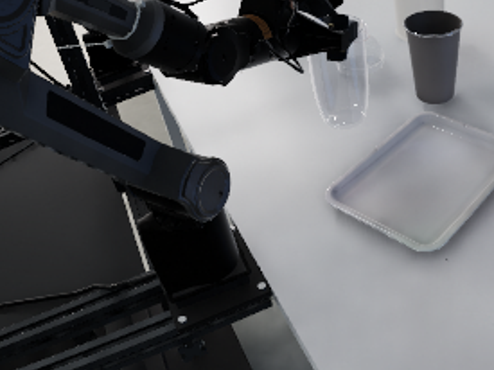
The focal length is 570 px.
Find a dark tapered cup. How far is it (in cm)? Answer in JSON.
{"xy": [437, 74], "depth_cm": 80.3}
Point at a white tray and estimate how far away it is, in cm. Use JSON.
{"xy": [403, 180], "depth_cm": 72.7}
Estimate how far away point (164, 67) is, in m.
0.497
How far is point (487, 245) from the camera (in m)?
0.621
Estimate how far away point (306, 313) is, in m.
0.600
